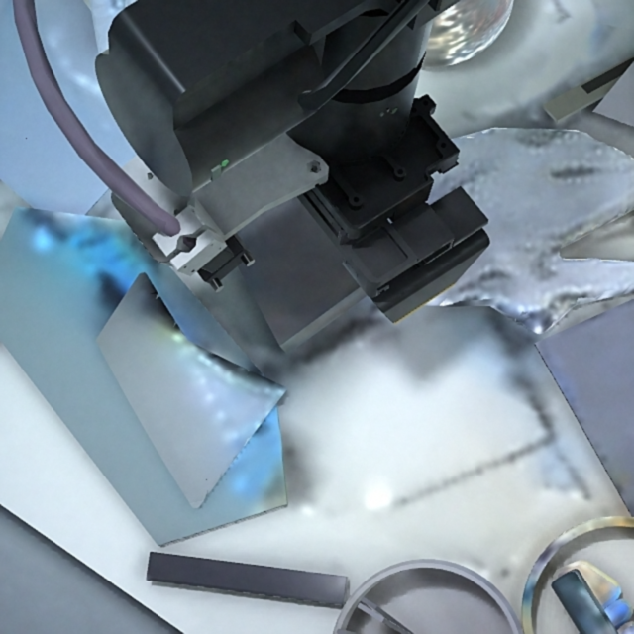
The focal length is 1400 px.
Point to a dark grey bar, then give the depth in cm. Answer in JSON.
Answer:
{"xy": [239, 580], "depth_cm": 67.9}

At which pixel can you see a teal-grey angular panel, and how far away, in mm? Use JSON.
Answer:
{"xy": [55, 343], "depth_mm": 719}

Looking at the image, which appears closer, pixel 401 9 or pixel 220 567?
pixel 401 9

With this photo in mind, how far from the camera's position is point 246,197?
0.560 meters

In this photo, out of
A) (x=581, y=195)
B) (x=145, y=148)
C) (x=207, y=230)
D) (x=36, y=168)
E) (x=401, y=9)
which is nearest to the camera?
(x=401, y=9)

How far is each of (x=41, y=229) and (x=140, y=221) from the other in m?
0.168

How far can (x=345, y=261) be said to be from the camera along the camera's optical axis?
0.582 metres

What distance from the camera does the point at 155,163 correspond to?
0.496 m

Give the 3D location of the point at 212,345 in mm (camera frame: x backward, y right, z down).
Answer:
(-708, -53, 14)

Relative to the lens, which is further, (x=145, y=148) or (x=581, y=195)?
(x=581, y=195)

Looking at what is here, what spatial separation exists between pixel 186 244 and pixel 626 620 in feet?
0.915

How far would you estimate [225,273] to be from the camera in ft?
1.906

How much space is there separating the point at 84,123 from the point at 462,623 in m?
0.326

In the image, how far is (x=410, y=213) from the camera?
58.8cm

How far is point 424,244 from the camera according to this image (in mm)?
583

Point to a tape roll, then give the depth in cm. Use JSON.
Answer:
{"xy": [538, 563], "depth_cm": 65.2}

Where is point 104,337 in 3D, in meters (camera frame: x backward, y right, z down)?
(-0.713, -0.108, 0.010)

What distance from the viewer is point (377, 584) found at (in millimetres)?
639

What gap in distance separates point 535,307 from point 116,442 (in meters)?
0.219

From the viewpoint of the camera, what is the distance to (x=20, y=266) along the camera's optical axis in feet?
2.392
